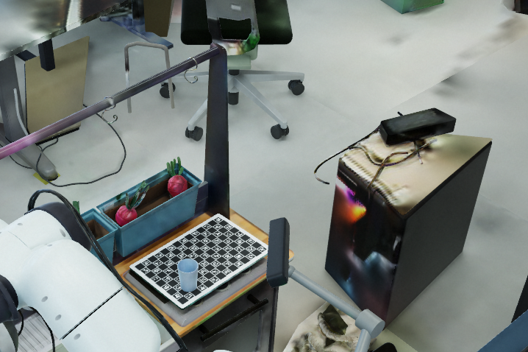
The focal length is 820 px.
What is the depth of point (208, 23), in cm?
326.0
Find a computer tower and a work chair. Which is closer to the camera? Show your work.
Computer tower: at (383, 204), depth ≈ 238.7 cm
Work chair: at (237, 15), depth ≈ 309.8 cm
Compare the depths: 238.7 < 309.8
Answer: computer tower
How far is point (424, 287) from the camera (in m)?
2.748
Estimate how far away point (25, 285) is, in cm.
107.9
